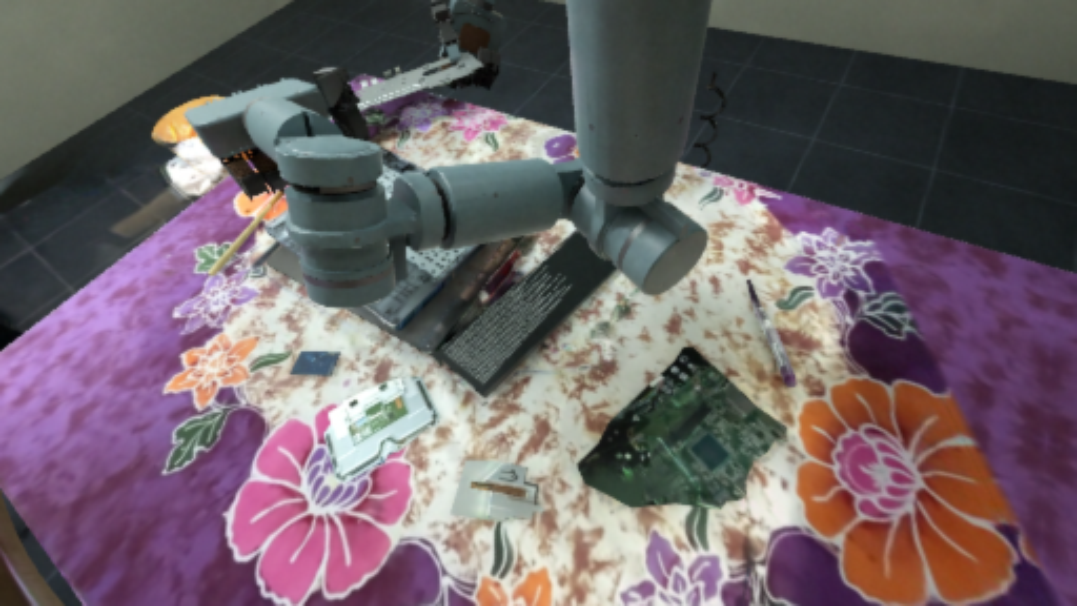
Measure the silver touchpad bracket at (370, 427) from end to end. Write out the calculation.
Actual span ≈ 12.1 cm
Edge pixels: (328, 450), (431, 396)
Apparent span = √((431 - 328)² + (450 - 396)²) = 116 px
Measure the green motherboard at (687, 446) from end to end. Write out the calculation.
Actual span ≈ 16.0 cm
Edge pixels: (637, 506), (738, 387)
Apparent span = √((738 - 637)² + (506 - 387)²) = 156 px
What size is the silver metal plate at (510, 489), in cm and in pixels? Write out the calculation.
Actual span ≈ 8.0 cm
Edge pixels: (458, 485), (538, 497)
Apparent span = √((538 - 458)² + (497 - 485)²) = 81 px
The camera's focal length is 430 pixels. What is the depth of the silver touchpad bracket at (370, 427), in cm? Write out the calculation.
Distance from the camera = focal length × actual span / apparent span = 430 × 12.1 / 116 = 44.9 cm
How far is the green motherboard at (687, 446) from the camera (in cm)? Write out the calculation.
Distance from the camera = focal length × actual span / apparent span = 430 × 16.0 / 156 = 44.1 cm
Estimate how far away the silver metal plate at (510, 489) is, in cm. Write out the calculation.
Distance from the camera = focal length × actual span / apparent span = 430 × 8.0 / 81 = 42.5 cm
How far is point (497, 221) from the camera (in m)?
0.344
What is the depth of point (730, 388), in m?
0.446
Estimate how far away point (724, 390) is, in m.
0.446
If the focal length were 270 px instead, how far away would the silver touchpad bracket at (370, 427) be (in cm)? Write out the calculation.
Distance from the camera = focal length × actual span / apparent span = 270 × 12.1 / 116 = 28.2 cm
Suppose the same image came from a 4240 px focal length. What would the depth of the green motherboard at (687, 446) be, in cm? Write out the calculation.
Distance from the camera = focal length × actual span / apparent span = 4240 × 16.0 / 156 = 434.9 cm
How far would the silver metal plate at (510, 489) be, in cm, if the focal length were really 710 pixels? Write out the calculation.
Distance from the camera = focal length × actual span / apparent span = 710 × 8.0 / 81 = 70.1 cm
